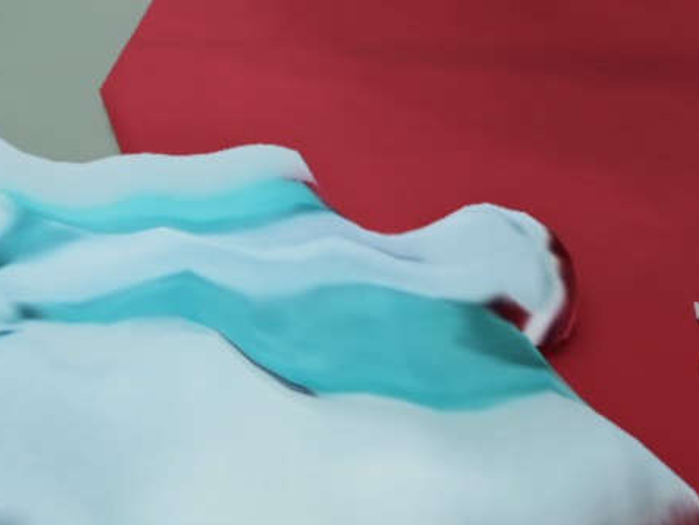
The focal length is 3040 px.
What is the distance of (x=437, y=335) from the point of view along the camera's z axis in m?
0.344

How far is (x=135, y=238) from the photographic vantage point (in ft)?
1.151

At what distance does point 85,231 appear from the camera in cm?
35.6

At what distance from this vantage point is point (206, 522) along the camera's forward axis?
29.9 centimetres

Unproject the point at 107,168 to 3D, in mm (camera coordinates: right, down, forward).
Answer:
(-31, -12, 385)

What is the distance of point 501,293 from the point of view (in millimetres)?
358

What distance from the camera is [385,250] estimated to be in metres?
0.365

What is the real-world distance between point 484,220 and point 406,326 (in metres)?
0.031

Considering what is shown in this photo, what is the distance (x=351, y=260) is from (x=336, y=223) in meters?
0.013

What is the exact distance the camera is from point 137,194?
1.229 ft

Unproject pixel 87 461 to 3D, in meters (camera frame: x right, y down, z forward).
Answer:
(-0.026, 0.020, 0.304)

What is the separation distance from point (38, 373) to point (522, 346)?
0.060m

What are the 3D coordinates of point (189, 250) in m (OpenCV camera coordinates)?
(-0.018, -0.001, 0.345)

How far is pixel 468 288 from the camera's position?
0.359m

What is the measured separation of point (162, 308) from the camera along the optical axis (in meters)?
0.326
